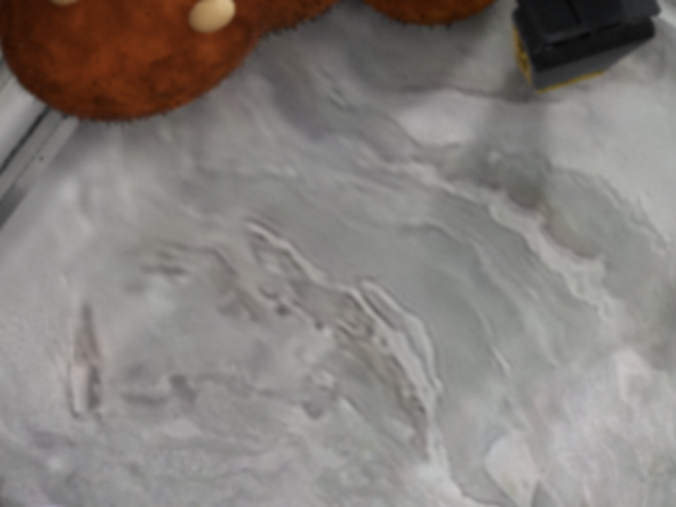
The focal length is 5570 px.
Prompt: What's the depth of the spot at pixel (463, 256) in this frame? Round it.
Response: 2.4 metres.

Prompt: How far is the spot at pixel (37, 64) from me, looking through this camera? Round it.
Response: 2.3 metres.

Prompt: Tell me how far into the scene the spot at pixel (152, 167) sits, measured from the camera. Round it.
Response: 2.4 metres.

